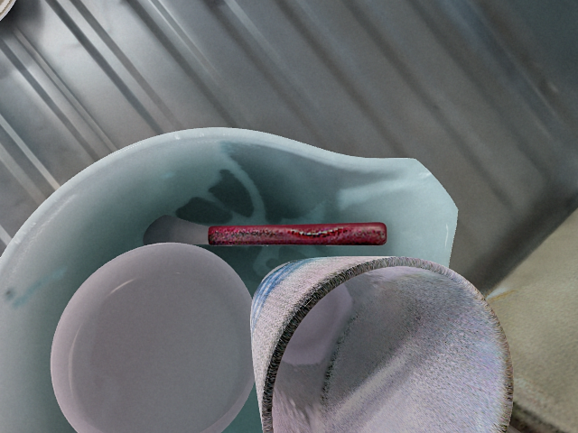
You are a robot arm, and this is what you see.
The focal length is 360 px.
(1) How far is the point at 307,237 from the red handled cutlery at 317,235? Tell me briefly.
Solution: 6 mm
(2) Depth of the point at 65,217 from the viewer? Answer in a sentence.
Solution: Its depth is about 177 mm.
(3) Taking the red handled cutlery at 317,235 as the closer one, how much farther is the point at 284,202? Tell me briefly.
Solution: 52 mm, approximately.
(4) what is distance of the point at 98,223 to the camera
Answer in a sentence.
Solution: The camera is 209 mm from the point at 98,223.
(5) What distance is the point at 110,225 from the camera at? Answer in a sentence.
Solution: I'd say 221 mm.
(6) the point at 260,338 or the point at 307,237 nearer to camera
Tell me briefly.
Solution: Going with the point at 260,338.
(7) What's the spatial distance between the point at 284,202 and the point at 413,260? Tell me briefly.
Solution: approx 137 mm
